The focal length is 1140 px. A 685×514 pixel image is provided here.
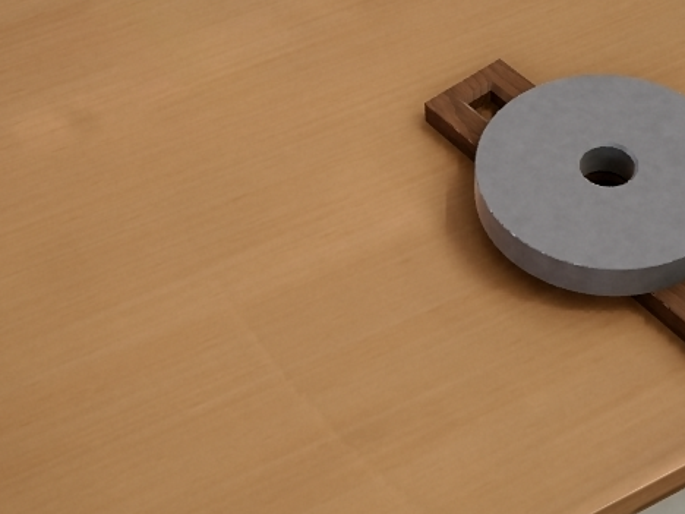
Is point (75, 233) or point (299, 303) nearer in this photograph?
point (299, 303)

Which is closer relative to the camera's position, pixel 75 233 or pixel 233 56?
pixel 75 233

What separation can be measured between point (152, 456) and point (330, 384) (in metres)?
0.053

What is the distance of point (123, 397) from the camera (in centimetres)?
33.1

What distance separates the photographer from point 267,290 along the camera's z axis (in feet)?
1.150

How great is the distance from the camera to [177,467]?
0.316m

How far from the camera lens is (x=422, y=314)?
0.340 metres

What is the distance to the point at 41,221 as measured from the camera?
0.376 metres

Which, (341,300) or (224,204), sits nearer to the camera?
(341,300)

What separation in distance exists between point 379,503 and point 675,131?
0.145 m

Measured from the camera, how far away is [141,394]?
1.087 ft

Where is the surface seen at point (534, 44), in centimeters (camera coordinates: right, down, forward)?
(7.0, -7.7, 40.9)

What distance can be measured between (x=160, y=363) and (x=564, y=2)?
0.205m

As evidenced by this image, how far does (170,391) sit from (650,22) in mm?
220

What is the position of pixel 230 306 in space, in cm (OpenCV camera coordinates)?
(-3.4, 1.5, 34.8)

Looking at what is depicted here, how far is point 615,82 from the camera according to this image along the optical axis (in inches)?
14.23

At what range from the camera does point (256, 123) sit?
15.59 inches
